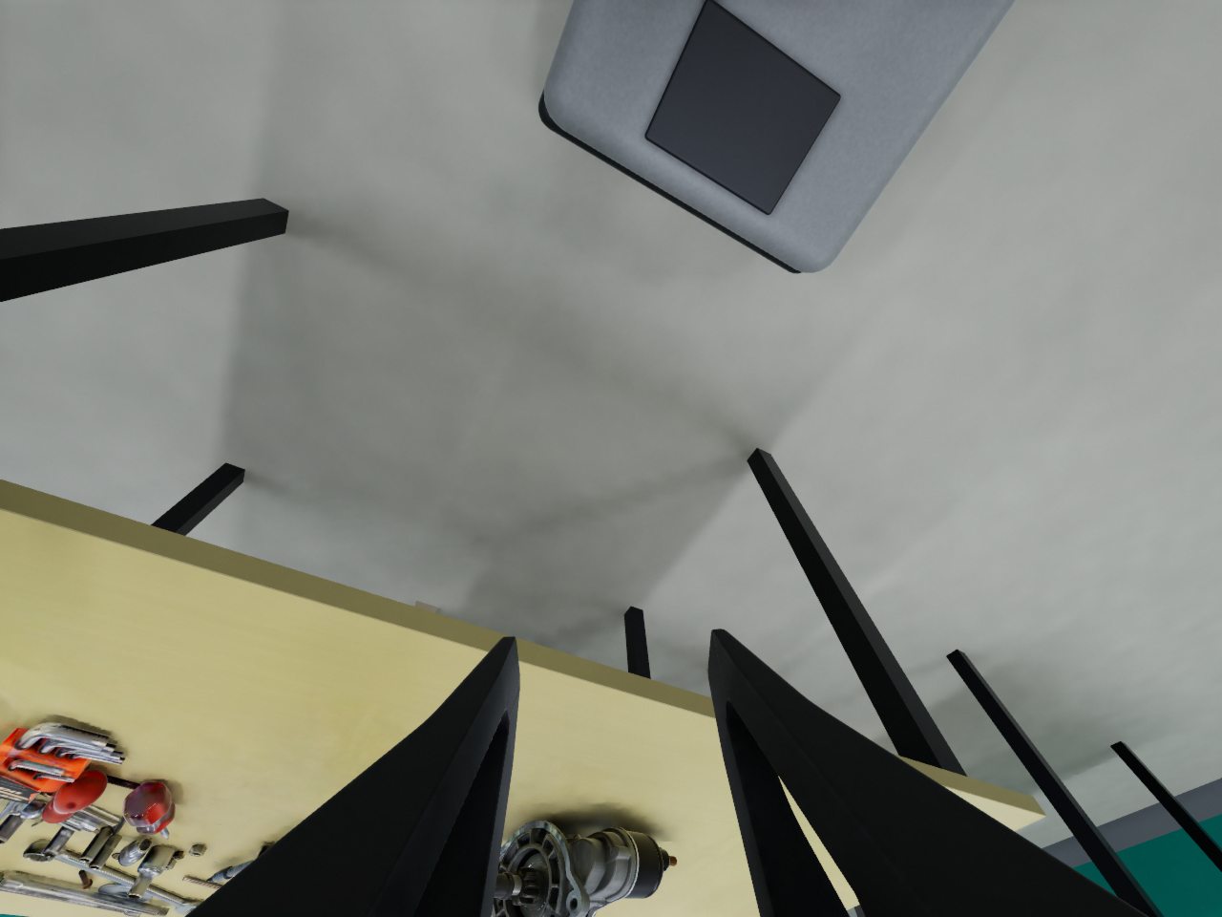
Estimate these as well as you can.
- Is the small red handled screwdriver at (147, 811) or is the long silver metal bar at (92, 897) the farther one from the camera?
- the long silver metal bar
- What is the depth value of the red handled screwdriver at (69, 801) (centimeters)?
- 36.6 centimeters
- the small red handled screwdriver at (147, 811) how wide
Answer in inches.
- 1.7 inches
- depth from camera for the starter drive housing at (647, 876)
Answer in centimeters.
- 44.0 centimeters
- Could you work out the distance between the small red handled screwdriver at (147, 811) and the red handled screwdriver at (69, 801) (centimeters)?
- 5.1 centimeters
